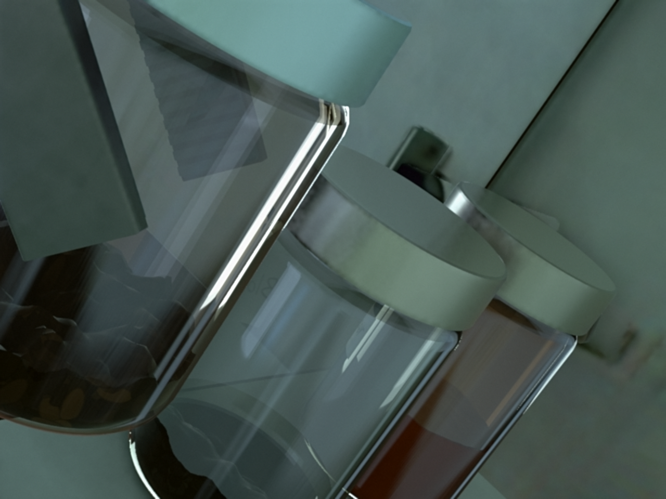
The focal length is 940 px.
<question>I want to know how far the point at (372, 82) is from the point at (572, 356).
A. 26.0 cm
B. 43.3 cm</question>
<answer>A. 26.0 cm</answer>
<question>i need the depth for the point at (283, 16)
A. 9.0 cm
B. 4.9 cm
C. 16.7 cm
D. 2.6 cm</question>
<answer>C. 16.7 cm</answer>
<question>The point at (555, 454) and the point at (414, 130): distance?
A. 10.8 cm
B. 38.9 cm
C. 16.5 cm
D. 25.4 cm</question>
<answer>C. 16.5 cm</answer>
